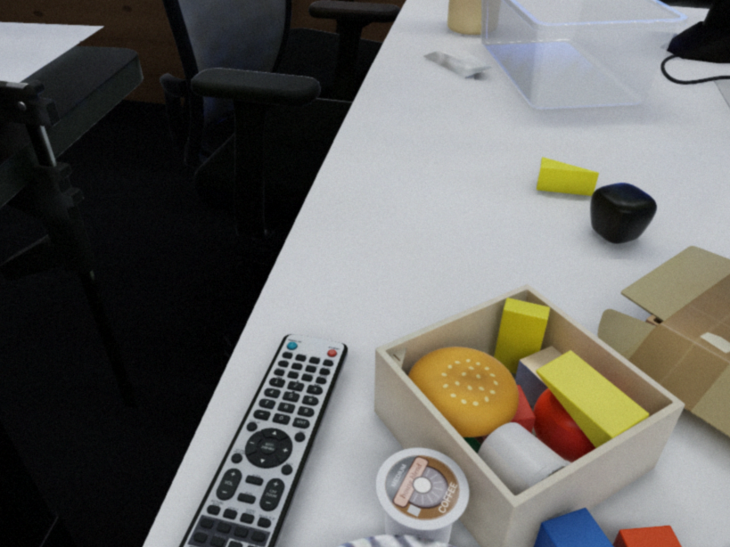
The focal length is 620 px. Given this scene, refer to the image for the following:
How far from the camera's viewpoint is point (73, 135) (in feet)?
1.63

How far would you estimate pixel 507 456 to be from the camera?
0.37m

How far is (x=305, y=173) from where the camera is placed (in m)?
1.24

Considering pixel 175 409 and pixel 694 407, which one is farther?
pixel 175 409

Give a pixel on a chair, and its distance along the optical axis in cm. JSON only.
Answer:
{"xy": [245, 177], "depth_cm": 109.7}

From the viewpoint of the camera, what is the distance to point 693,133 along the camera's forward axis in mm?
804

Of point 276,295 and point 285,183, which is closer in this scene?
point 276,295

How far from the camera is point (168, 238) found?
1.92 m

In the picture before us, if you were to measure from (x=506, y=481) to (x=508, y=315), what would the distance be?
0.12 m

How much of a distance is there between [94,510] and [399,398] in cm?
103.4

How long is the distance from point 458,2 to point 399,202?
60.0 cm

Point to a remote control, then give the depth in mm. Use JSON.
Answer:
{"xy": [261, 477], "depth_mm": 374}

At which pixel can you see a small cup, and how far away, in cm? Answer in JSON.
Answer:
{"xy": [422, 480], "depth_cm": 34.6}

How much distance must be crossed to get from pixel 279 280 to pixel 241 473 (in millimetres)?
219

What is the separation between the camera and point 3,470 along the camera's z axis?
0.57 m

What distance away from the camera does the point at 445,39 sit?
1.11 metres

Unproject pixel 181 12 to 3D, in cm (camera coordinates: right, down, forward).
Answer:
(-30.2, -42.9, 101.5)

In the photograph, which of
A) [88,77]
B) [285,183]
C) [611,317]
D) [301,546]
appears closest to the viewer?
[301,546]

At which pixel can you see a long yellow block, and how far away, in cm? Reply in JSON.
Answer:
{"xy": [611, 410], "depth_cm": 36.6}

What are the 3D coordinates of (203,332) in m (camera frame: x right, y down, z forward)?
(-0.414, 0.152, 1.587)

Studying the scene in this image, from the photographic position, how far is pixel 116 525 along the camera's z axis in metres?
1.17
